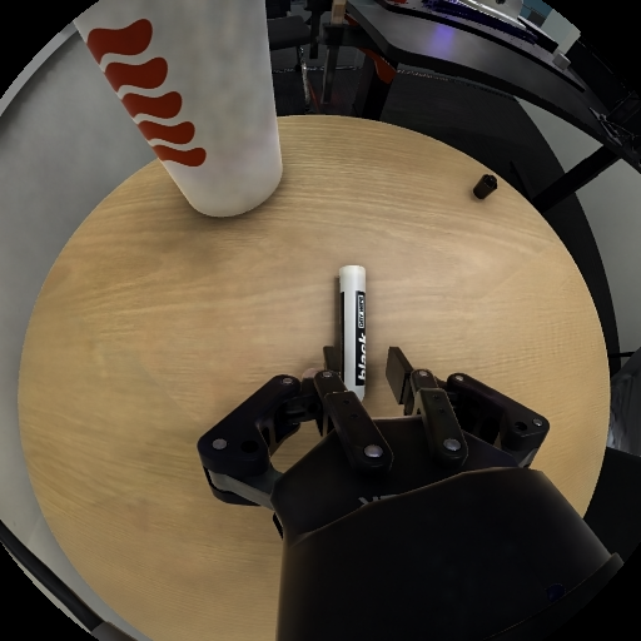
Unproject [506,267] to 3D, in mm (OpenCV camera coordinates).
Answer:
(176, -50, 208)

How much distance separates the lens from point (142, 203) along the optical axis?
0.664 feet

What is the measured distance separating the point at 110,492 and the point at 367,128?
1.448 feet

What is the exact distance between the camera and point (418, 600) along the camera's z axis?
0.019m

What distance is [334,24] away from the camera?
210 mm

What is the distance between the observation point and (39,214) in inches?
9.67

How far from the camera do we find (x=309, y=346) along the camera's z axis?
0.190m

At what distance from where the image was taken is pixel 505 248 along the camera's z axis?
8.32 inches

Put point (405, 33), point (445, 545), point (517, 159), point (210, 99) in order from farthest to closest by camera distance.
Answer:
point (517, 159) → point (405, 33) → point (210, 99) → point (445, 545)

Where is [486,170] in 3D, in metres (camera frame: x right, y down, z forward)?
(0.184, -0.166, 0.226)

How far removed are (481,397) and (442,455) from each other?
51 millimetres

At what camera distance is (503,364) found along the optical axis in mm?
194

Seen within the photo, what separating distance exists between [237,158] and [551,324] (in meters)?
0.312

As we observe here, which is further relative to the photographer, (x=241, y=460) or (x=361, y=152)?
(x=361, y=152)

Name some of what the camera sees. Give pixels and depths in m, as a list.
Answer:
- black marker cap [482,193]: 0.208 m
- white marker [356,331]: 0.175 m

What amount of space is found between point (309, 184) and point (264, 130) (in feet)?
0.254

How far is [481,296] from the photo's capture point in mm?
202

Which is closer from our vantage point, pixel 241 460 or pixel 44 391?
pixel 241 460
